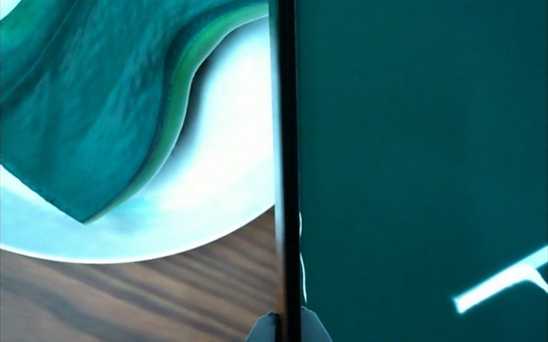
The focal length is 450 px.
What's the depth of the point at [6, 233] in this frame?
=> 6.1 inches
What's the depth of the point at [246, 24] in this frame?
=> 6.6 inches
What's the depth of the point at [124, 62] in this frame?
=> 5.3 inches
